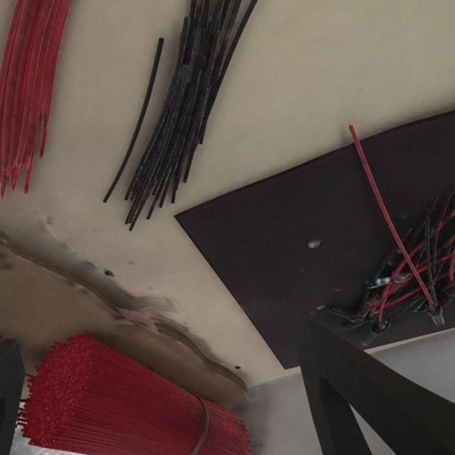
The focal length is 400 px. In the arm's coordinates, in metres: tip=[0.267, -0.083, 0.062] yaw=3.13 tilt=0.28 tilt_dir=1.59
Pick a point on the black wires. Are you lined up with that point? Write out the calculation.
Black wires: at (187, 144)
Where the gripper would land: (156, 215)
Error right in the image ≈ 0.010 m
Error up in the image ≈ 0.033 m
Image right, in the arm's axes = (cos(yaw), sin(yaw)) = (cos(3.13), sin(3.13)) = (-1.000, 0.012)
Image up, in the arm's axes = (-sin(yaw), cos(yaw)) = (-0.012, -1.000)
Move = error right · image right + error up · image up = 0.010 · (-1.000, 0.012) + 0.033 · (-0.012, -1.000) = (-0.010, -0.033) m
Goal = tip + move = (0.267, -0.083) + (-0.010, -0.033) = (0.257, -0.116) m
Length of the move = √((-0.010)² + (-0.033)²) = 0.034 m
Lined up (within 0.02 m)? 0.034 ≥ 0.02, so no
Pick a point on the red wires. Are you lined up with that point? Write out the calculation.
Red wires: at (36, 53)
Where the gripper would land: (156, 215)
Error right in the image ≈ -0.029 m
Error up in the image ≈ 0.062 m
Image right, in the arm's axes = (cos(yaw), sin(yaw)) = (cos(3.13), sin(3.13)) = (-1.000, 0.012)
Image up, in the arm's axes = (-sin(yaw), cos(yaw)) = (-0.012, -1.000)
Move = error right · image right + error up · image up = -0.029 · (-1.000, 0.012) + 0.062 · (-0.012, -1.000) = (0.028, -0.062) m
Goal = tip + move = (0.267, -0.083) + (0.028, -0.062) = (0.295, -0.145) m
Length of the move = √(0.028² + (-0.062)²) = 0.068 m
Lined up (within 0.02 m)? 0.068 ≥ 0.02, so no
